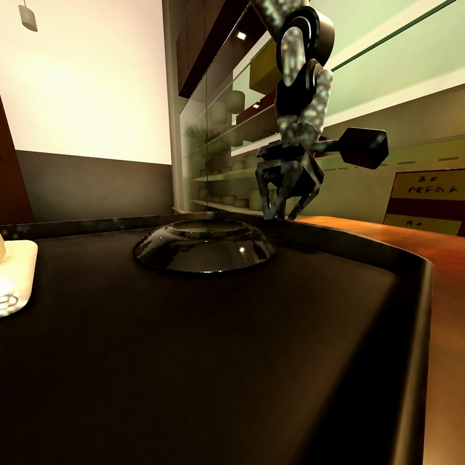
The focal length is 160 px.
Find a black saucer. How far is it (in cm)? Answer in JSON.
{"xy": [229, 245], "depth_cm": 13.6}
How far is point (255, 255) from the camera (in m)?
0.139
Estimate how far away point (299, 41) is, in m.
0.209
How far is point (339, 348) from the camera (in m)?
0.066
